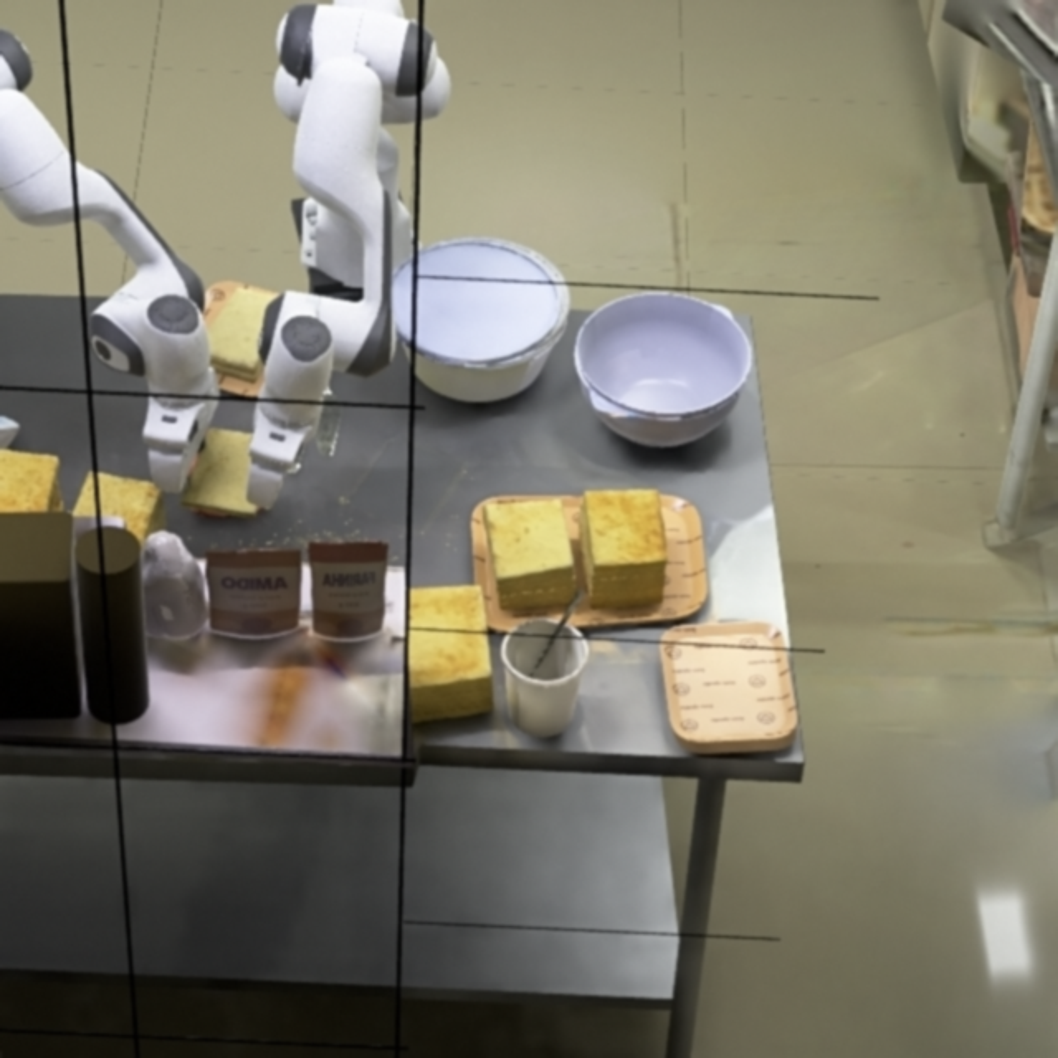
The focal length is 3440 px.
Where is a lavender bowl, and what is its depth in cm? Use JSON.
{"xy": [690, 384], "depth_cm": 513.4}
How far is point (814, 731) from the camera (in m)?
5.755
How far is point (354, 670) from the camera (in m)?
4.410
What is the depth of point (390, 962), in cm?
513.3
